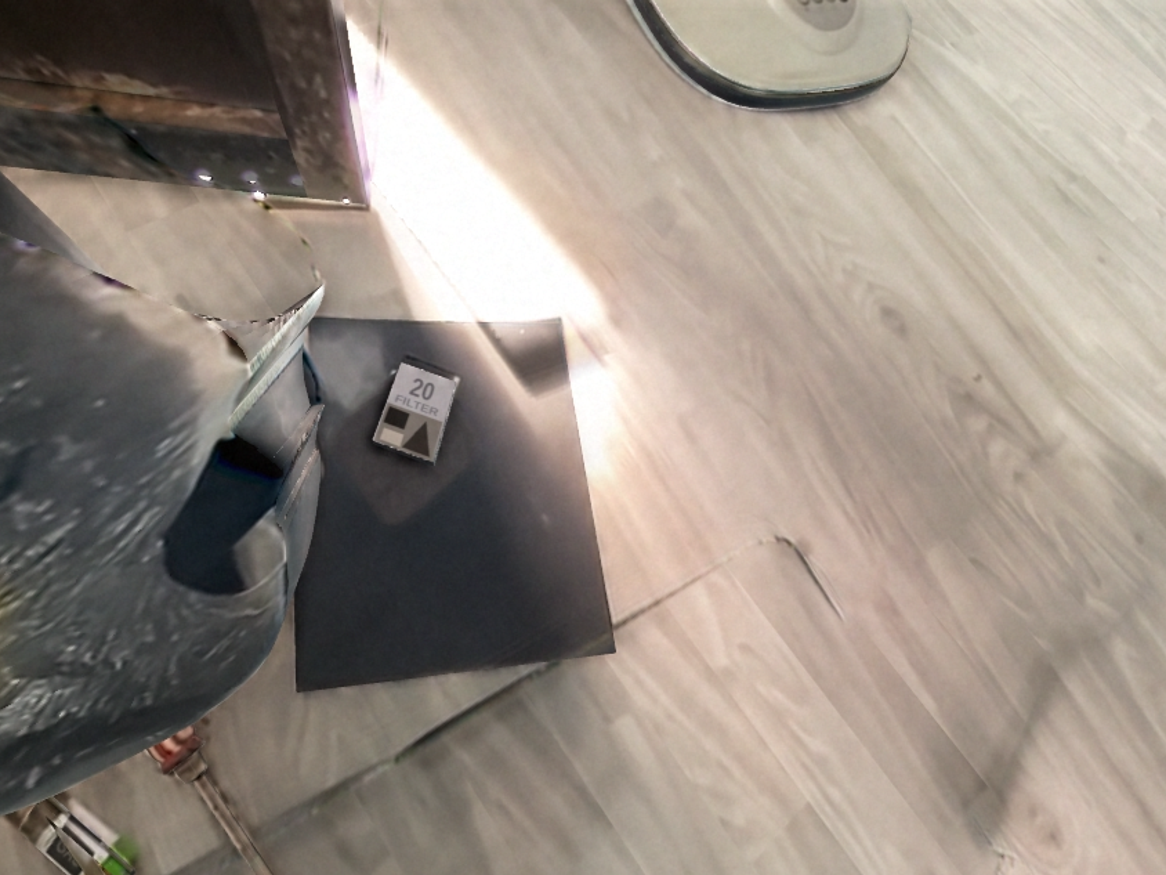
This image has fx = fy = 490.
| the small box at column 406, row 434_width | 0.050 m |
